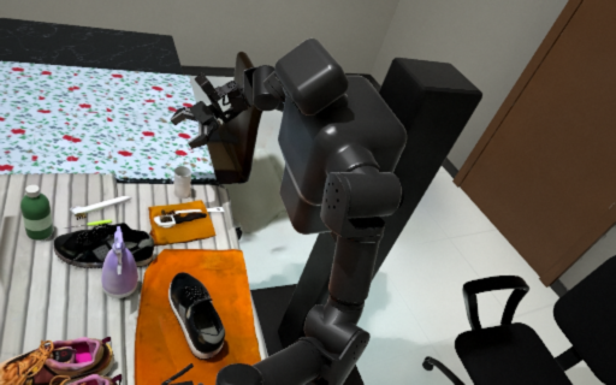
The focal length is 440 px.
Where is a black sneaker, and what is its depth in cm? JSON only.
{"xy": [200, 311], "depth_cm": 111.4}
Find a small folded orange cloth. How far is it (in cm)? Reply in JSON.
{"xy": [205, 229], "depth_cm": 133.8}
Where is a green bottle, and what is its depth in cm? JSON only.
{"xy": [40, 224], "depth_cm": 113.3}
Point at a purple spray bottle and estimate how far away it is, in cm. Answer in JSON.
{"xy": [123, 286], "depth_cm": 108.4}
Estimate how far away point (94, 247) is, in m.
1.12
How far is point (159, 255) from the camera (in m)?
1.23
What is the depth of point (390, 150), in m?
0.93
